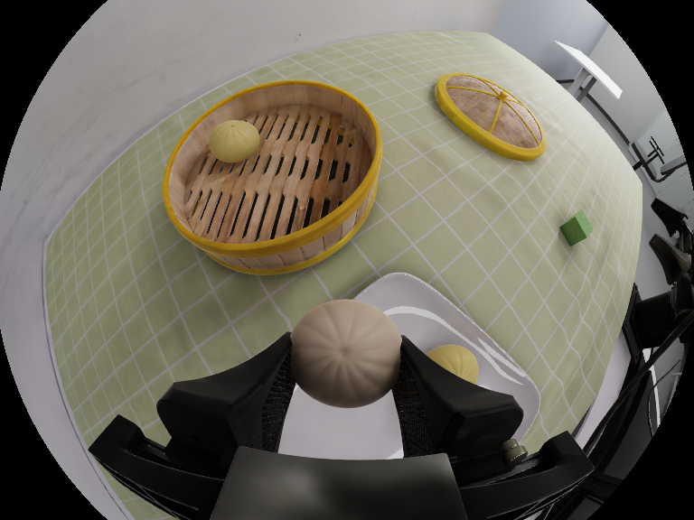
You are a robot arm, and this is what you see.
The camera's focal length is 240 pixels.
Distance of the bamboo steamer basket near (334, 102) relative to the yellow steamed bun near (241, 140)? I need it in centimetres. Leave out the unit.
11.7
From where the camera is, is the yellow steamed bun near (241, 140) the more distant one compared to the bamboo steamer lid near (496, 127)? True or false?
false
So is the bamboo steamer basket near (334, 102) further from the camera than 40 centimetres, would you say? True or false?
false
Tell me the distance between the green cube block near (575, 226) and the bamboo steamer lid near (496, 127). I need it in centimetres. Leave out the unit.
17.9
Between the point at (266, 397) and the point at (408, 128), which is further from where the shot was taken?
point at (408, 128)
